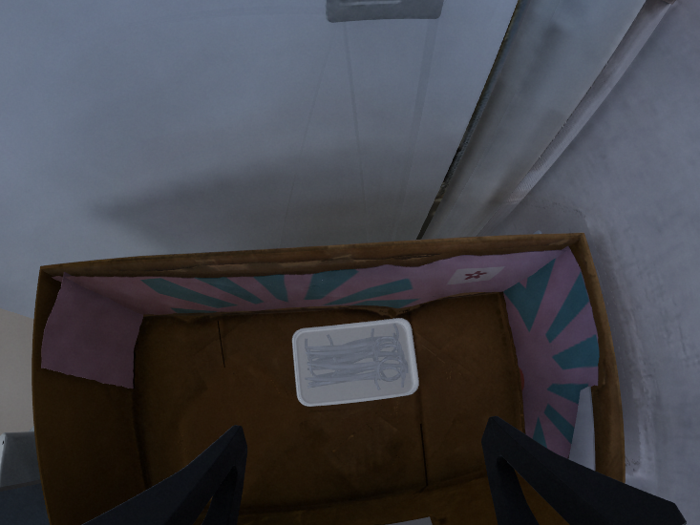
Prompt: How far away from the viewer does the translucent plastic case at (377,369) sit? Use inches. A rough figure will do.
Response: 9 in

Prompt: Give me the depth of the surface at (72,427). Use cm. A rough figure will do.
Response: 15 cm

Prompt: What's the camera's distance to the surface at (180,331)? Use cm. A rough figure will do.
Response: 24 cm

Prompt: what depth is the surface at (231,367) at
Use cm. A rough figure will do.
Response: 23 cm

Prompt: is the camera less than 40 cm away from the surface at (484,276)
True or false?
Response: True

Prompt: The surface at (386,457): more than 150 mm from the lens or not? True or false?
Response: True

